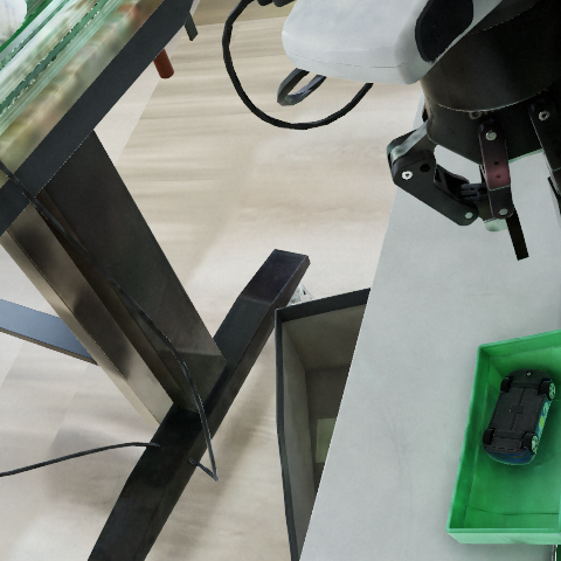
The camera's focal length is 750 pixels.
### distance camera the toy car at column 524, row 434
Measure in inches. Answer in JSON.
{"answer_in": 18.7}

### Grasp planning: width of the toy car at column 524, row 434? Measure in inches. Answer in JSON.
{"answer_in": 1.3}

